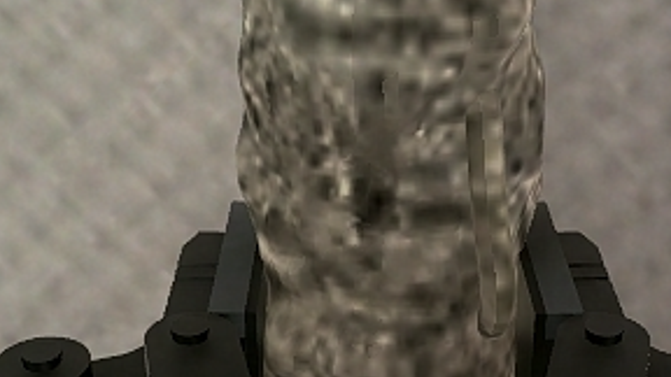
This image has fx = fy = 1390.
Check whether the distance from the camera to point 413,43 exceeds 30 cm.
no
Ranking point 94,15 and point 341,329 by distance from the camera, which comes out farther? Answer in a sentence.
Of the two, point 94,15 and point 341,329, the farther is point 94,15.
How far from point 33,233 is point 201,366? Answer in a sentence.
The 3D distance between point 201,366 and point 33,233 comes to 12.5 cm.
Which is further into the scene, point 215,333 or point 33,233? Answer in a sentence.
Of point 215,333 and point 33,233, the more remote from the camera is point 33,233.
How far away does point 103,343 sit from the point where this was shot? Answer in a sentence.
The depth of point 103,343 is 29.7 cm.
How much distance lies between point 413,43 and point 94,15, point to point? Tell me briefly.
Straight-line distance, point 413,43 to point 94,15: 11.3 cm.
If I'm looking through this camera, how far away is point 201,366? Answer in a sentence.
Point 201,366 is at a depth of 17.3 cm.
